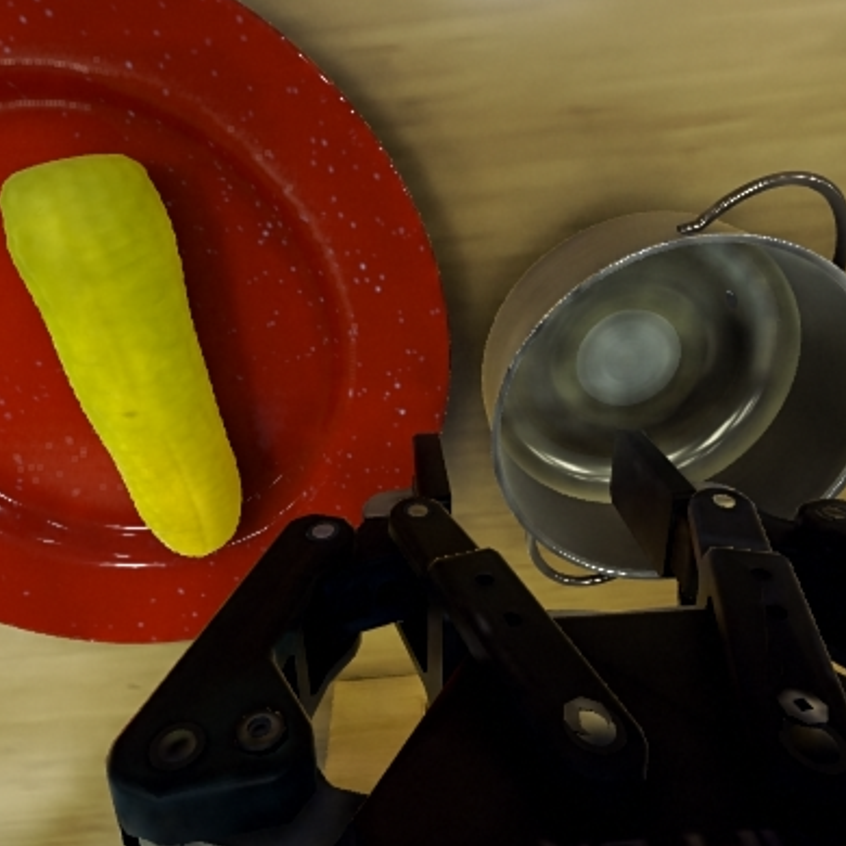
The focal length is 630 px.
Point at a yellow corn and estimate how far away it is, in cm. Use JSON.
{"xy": [98, 235], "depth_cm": 17.6}
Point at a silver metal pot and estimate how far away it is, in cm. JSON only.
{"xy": [695, 352], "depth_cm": 24.1}
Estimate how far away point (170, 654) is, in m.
0.30
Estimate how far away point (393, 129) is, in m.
0.20
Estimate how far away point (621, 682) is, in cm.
8.5
